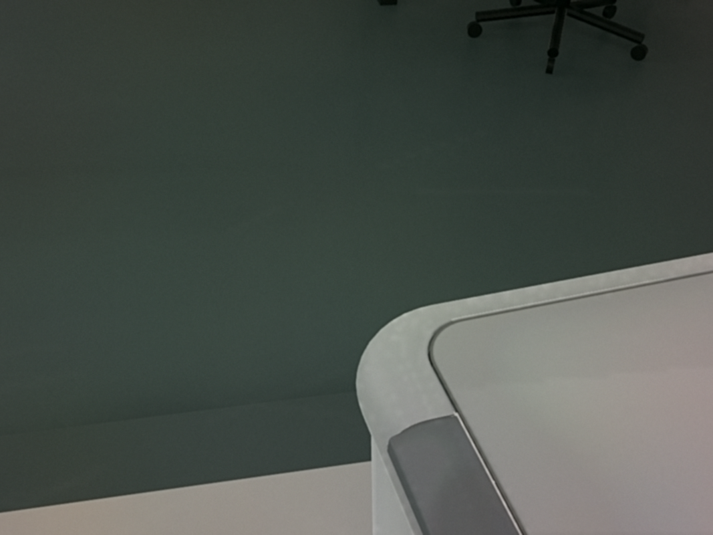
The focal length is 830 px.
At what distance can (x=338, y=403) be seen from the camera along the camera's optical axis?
170.9 cm

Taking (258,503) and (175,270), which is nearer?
(258,503)

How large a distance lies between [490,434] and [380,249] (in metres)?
1.857

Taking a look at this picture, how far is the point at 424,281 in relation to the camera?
79.67 inches

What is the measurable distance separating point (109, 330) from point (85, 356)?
88 millimetres

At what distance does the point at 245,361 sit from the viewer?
1791 millimetres

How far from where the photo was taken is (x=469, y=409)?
264mm

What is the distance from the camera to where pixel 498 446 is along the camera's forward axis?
0.253 meters

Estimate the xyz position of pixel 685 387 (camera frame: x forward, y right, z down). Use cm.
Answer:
(27.6, 10.7, 3.9)

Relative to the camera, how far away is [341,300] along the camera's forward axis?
1.956 meters

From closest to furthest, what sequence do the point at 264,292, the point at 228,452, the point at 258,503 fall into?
the point at 258,503 < the point at 228,452 < the point at 264,292

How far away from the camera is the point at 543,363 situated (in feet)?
0.923

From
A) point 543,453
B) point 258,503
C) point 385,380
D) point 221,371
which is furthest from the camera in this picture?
point 221,371

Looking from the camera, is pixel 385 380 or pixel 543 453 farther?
pixel 385 380

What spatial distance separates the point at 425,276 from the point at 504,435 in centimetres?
178.5

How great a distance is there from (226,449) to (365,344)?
408mm

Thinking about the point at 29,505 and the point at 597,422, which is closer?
the point at 597,422

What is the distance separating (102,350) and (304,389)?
17.81 inches

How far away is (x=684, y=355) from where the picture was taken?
0.287m

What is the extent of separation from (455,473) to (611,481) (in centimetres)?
4.5

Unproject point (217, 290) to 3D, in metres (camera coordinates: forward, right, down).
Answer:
(1.964, -0.329, 0.055)

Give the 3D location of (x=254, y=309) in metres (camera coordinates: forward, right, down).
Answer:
(1.920, -0.236, 0.096)

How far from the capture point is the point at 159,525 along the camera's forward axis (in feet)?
2.035
